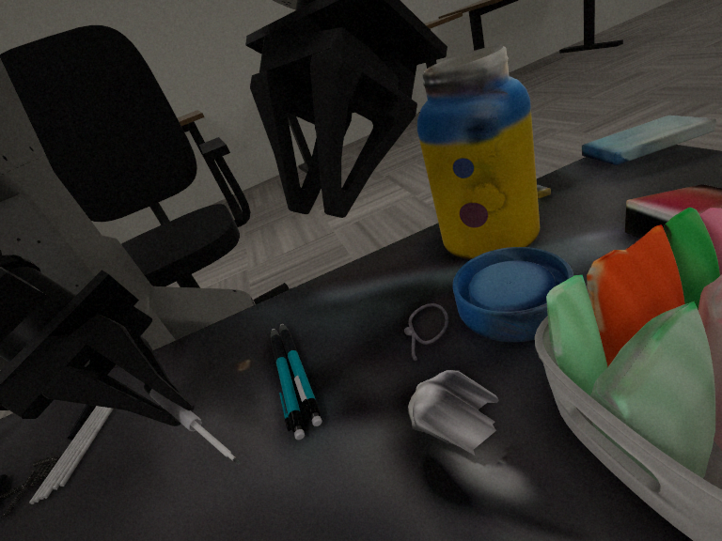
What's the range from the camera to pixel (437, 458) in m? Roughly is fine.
~0.24 meters

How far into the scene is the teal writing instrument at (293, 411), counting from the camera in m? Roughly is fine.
~0.29 meters

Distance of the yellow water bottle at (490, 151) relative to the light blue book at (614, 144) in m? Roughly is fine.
~0.27 meters

